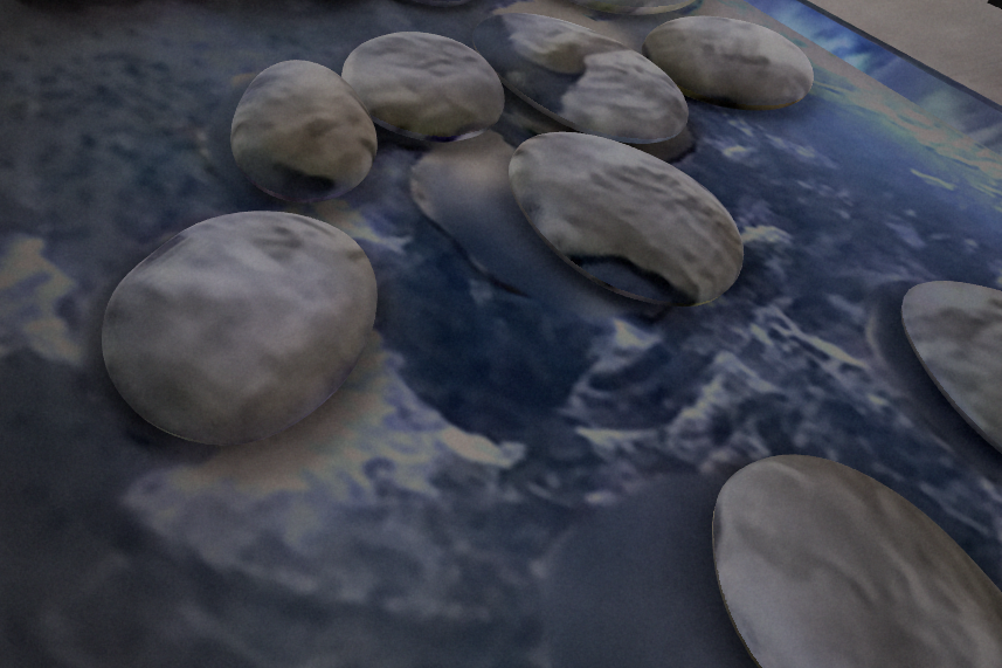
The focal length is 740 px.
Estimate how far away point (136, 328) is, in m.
0.234
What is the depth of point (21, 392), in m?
0.234
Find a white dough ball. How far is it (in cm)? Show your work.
Location: (755, 74)
Opposite edges: (642, 45), (813, 80)
Apparent size = √((813 − 642)² + (80 − 45)²) = 175 px
True size ≈ 9.0 cm
Depth = focal length × true size ÷ apparent size = 740 × 9.0 ÷ 175 = 38.1 cm
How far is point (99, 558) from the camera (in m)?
0.201
